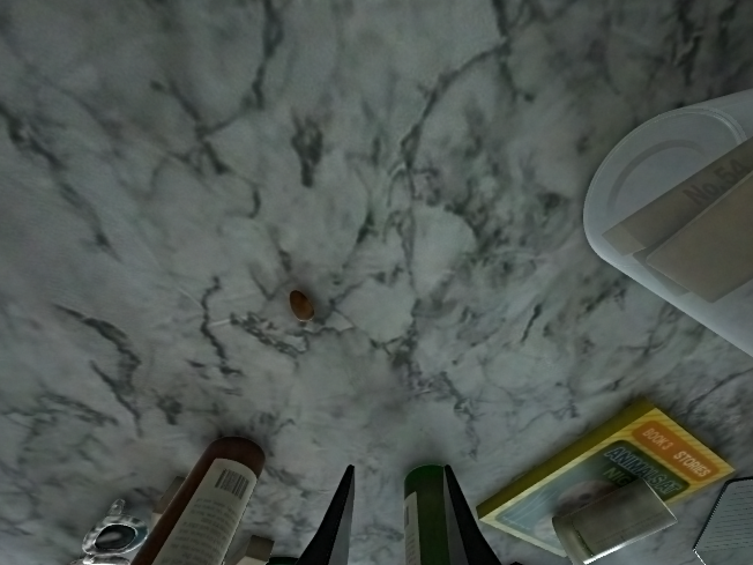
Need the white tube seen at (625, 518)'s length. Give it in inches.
~2.8 inches
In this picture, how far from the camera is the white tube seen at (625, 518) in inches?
~8.2 inches
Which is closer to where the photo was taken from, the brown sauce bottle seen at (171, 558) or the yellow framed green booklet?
the brown sauce bottle
